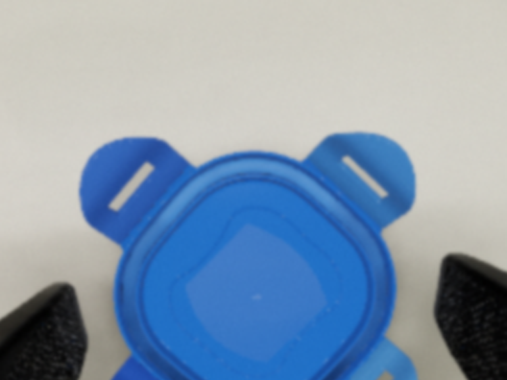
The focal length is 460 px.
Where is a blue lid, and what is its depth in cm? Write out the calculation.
Position in the image: (299, 282)
Endpoints: (112, 300), (395, 292)
Span in pixels = sqrt((395 - 112)**2 + (300 - 292)**2) = 283 px
Real span ~ 9.0 cm
Distance from the camera = focal length * real span / span in pixels = 460 * 9.0 / 283 = 14.6 cm
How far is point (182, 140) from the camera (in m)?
0.143
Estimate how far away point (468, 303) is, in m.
0.104
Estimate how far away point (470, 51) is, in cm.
14.8
